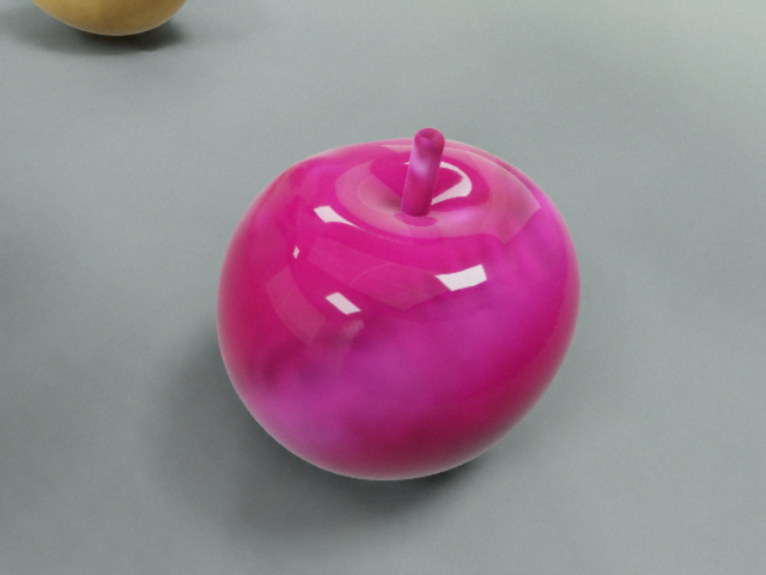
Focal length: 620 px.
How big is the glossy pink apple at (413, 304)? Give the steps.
Actual size ≈ 7.3 cm
Endpoints: (220, 348), (579, 267)
Apparent size = √((579 - 220)² + (348 - 267)²) = 368 px
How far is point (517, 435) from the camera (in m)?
0.17
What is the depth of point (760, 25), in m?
0.45
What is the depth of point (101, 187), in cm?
22.0
